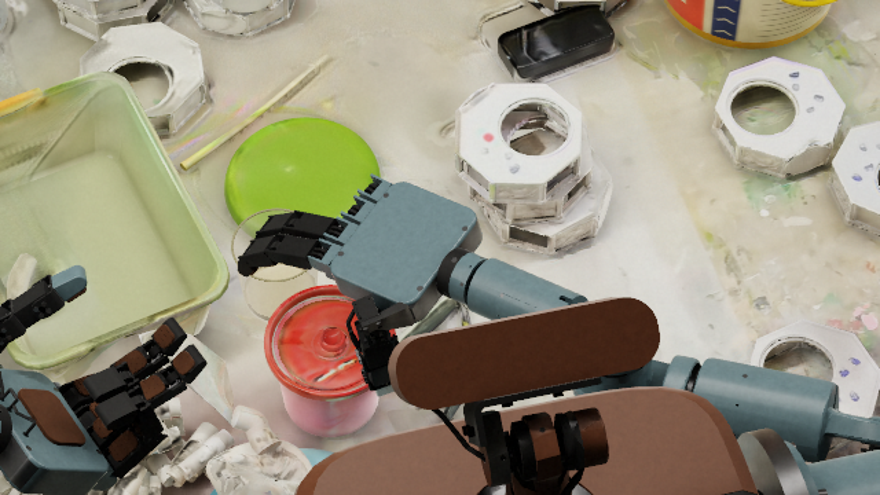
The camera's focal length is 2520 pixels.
<question>is the small black case at (531,62) over 10cm wide
(yes/no)</question>
<answer>No</answer>
<question>What's the real length of the small black case at (531,62), longest dimension in centimetres? Digits only.</question>
<answer>11</answer>
<question>What is the depth value of the small black case at (531,62) in centimetres? Digits only.</question>
<answer>248</answer>
